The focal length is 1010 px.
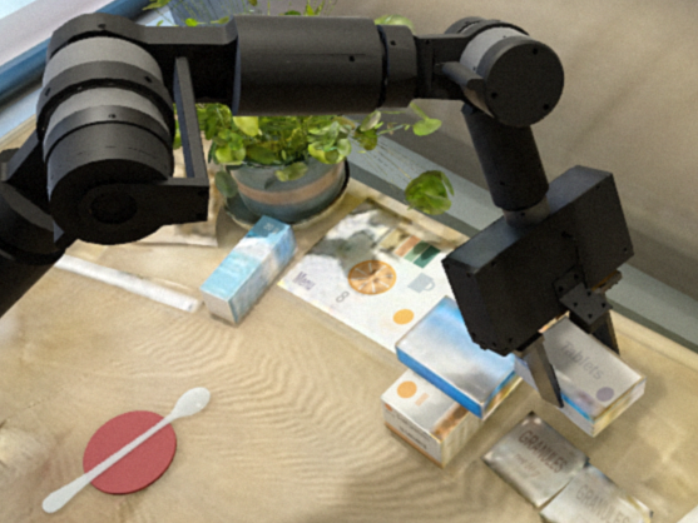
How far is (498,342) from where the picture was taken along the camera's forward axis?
793 mm

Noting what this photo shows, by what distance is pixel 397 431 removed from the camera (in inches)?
37.94

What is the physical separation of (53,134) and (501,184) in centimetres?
34.5

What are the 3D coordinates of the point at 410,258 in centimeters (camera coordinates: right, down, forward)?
(6.7, -0.3, 110.9)

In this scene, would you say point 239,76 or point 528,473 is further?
point 528,473

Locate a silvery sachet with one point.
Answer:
(543, 462)

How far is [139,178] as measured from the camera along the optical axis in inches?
21.78

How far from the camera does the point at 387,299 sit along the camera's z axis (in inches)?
42.41

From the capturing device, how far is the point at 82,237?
0.58 metres

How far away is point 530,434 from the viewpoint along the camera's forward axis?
0.95 m

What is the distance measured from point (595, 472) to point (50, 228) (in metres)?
0.54

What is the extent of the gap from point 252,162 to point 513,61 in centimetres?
47.3

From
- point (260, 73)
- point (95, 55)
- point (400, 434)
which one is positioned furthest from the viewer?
point (400, 434)

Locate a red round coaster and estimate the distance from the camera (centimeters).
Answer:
(132,477), 98.4 centimeters

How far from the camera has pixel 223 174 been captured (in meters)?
1.07

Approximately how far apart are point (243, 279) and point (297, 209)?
0.385 feet

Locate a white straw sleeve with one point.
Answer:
[176,290]

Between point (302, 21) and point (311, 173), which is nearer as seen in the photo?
point (302, 21)

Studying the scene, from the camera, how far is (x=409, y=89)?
2.206ft

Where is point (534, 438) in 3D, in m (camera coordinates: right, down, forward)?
(0.173, 0.165, 0.943)
